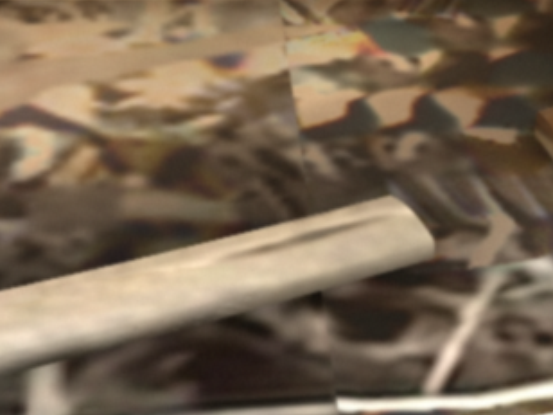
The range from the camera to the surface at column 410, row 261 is 34.6 cm.
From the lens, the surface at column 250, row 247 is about 34.2 cm away.
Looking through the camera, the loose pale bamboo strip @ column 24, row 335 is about 31.9 cm away.
